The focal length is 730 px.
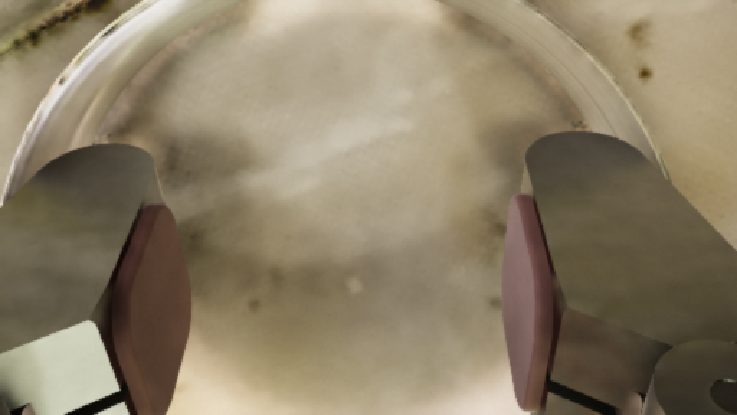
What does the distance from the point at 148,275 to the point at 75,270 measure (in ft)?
0.038

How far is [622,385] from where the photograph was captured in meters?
0.099

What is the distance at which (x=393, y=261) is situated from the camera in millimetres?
164

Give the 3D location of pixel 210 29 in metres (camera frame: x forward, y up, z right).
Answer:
(0.156, 0.038, -0.034)

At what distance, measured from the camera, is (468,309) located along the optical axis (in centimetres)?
16.6

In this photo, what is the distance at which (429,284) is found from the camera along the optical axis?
0.165 metres

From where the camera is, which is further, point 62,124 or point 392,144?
point 392,144

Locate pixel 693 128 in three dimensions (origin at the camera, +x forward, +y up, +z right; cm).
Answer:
(15.7, 1.7, 7.0)

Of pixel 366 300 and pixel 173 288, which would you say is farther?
pixel 366 300

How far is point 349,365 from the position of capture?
16.9cm

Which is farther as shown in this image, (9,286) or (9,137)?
(9,137)

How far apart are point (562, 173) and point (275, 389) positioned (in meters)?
0.087

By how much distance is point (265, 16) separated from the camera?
156 millimetres

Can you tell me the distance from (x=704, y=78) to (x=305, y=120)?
86 mm

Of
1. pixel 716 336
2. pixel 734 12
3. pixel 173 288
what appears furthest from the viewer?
pixel 734 12

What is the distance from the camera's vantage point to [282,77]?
158 mm

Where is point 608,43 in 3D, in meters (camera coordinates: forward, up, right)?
(0.155, 0.035, 0.051)

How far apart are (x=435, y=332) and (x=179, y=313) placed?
0.204 feet

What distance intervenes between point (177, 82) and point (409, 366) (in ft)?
0.271

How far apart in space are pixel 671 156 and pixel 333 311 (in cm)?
8.3

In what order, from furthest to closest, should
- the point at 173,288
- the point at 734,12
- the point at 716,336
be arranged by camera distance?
1. the point at 734,12
2. the point at 173,288
3. the point at 716,336

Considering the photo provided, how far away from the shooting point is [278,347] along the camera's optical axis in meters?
0.168

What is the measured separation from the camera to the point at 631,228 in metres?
0.110
